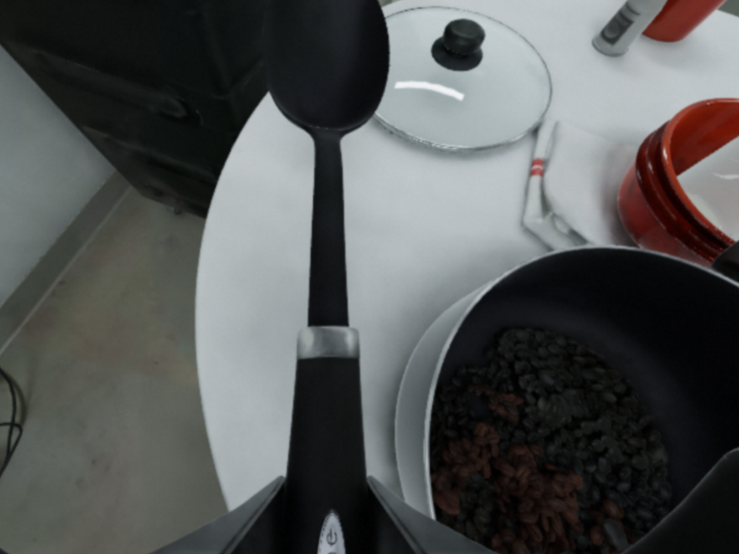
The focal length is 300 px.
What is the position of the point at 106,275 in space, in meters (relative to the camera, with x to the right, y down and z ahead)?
(-0.934, -0.009, 0.913)

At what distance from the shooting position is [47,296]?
2.821 feet

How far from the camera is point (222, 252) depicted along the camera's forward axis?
0.891 feet

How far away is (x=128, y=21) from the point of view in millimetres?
354

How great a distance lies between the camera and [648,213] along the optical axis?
0.294 m

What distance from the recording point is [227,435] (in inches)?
9.01

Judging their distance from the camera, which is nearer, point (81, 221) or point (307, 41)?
point (307, 41)

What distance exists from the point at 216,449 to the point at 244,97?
1.707ft

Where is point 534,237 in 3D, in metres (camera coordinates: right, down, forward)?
(0.158, -0.042, 0.331)

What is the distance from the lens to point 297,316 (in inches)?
10.47

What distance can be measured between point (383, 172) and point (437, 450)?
10.33 inches

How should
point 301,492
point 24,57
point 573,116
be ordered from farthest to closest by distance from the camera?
1. point 24,57
2. point 573,116
3. point 301,492

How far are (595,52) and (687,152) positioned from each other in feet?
0.677

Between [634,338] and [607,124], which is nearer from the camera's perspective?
[634,338]

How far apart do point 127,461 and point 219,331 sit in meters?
0.910

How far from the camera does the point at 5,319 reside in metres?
0.770

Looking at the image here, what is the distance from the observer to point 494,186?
0.344m
